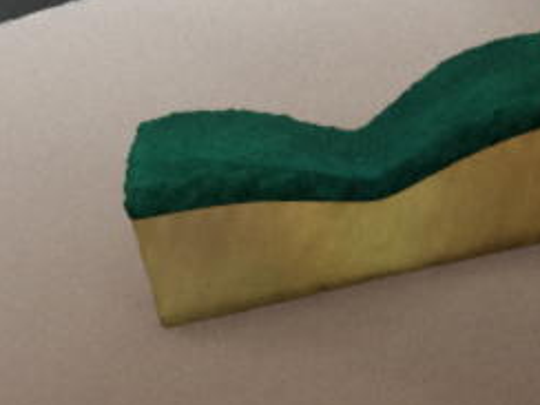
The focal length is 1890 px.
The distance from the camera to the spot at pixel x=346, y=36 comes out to 667 mm.
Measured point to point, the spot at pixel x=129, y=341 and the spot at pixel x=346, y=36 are 291 mm apart.
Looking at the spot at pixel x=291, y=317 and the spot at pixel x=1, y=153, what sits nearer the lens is the spot at pixel x=291, y=317.
